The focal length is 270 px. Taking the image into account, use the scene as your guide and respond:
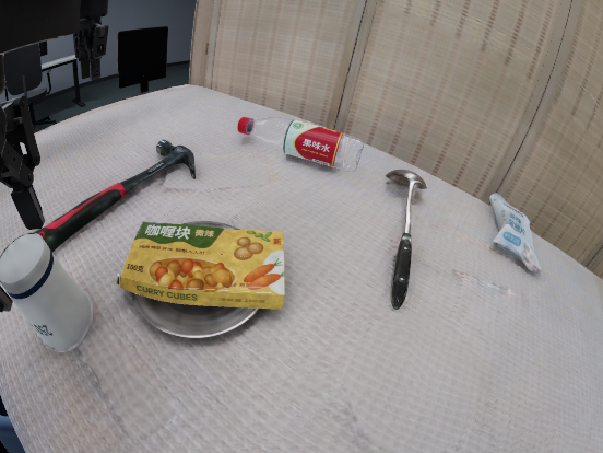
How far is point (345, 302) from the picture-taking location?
0.253m

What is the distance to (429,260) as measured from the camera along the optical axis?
314 mm

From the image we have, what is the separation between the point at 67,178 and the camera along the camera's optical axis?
319 mm

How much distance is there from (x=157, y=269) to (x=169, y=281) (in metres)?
0.017

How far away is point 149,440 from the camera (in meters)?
0.126

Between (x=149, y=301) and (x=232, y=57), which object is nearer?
(x=149, y=301)

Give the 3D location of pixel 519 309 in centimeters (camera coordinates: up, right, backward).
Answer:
(-11.6, 29.1, -26.5)

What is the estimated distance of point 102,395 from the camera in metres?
0.139

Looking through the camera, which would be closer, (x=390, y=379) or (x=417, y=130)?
(x=390, y=379)

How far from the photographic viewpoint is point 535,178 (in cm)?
50.9

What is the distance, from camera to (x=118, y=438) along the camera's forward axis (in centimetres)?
11.9

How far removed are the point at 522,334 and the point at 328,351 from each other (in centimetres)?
25.4

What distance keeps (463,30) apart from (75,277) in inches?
31.95

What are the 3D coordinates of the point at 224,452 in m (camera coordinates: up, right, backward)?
(-0.157, -0.056, -0.135)

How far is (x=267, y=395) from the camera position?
175mm

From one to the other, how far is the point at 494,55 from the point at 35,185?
3.145 ft

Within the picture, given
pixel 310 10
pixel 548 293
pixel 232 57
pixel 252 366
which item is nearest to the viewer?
pixel 252 366
